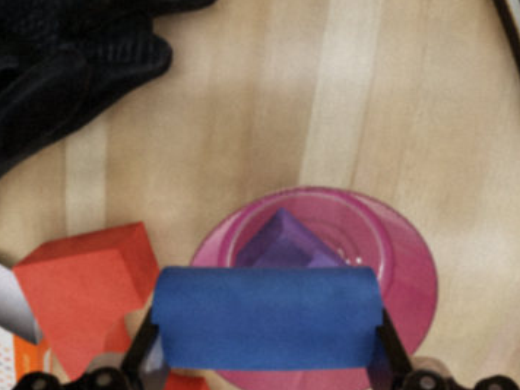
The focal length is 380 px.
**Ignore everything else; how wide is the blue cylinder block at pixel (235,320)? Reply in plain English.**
Probably around 0.036 m.

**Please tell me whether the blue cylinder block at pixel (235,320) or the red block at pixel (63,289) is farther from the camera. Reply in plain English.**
The red block, it's more distant.

